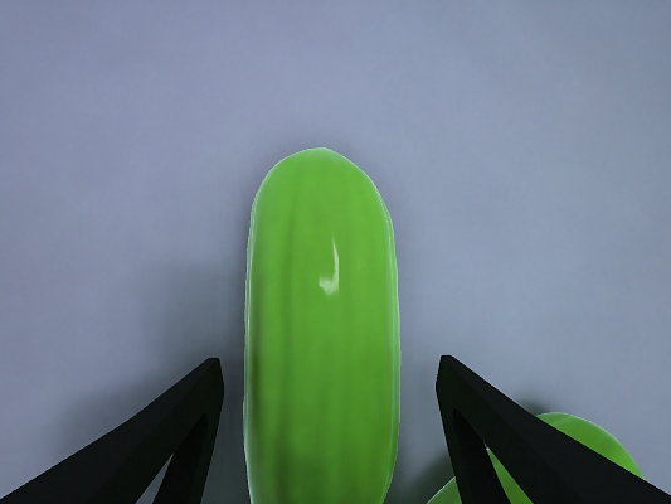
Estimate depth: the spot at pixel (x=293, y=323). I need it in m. 0.086
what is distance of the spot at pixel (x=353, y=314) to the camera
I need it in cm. 8.6
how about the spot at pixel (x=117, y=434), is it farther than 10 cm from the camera No
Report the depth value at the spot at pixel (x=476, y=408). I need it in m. 0.081
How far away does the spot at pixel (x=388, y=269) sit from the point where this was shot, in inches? 3.7
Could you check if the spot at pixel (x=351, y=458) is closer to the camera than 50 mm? No
